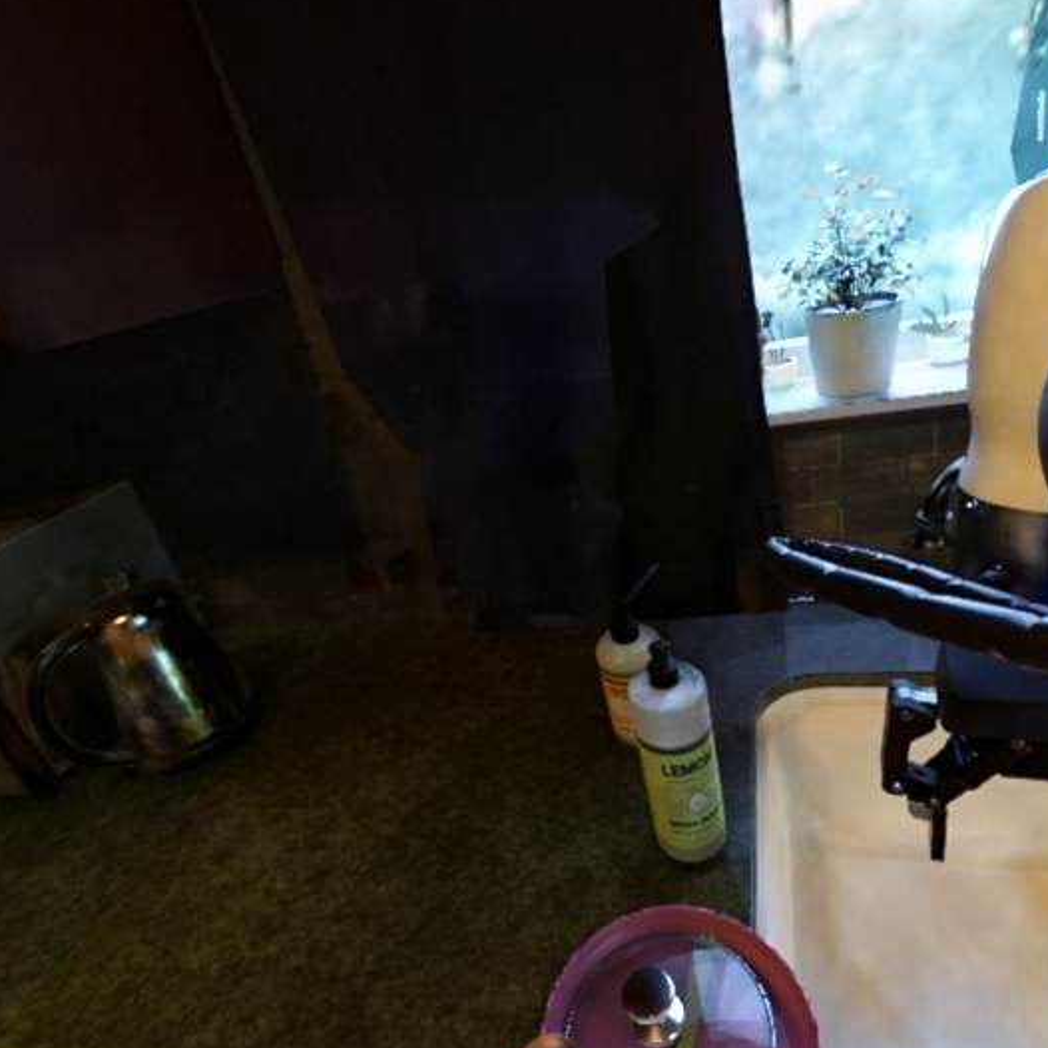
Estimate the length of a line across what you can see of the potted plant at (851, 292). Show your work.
True size ~ 12.6 cm
Edge pixels: (781, 273), (902, 307)
Size in pixels = sqrt((902 - 781)**2 + (307 - 273)**2) = 126 px
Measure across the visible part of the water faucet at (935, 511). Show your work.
True size ~ 6.5 cm
Edge pixels: (932, 553), (939, 476)
Size in pixels = sqrt((939 - 932)**2 + (553 - 476)**2) = 77 px
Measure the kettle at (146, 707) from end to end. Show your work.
True size ~ 23.4 cm
Edge pixels: (93, 601), (179, 774)
Size in pixels = sqrt((179 - 93)**2 + (774 - 601)**2) = 193 px
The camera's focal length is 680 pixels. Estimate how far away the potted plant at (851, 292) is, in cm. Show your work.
Distance = focal length * true size / size in pixels = 680 * 12.6 / 126 = 68.0 cm
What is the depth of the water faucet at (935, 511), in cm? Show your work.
Distance = focal length * true size / size in pixels = 680 * 6.5 / 77 = 57.4 cm
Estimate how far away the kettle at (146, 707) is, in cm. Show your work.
Distance = focal length * true size / size in pixels = 680 * 23.4 / 193 = 82.4 cm
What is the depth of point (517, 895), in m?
0.596
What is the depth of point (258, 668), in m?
1.039
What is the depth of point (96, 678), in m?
0.923
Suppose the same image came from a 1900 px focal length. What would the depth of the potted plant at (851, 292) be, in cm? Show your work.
Distance = focal length * true size / size in pixels = 1900 * 12.6 / 126 = 190.0 cm
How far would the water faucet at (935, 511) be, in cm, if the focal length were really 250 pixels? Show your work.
Distance = focal length * true size / size in pixels = 250 * 6.5 / 77 = 21.1 cm
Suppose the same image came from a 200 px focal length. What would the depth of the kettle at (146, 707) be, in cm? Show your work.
Distance = focal length * true size / size in pixels = 200 * 23.4 / 193 = 24.2 cm
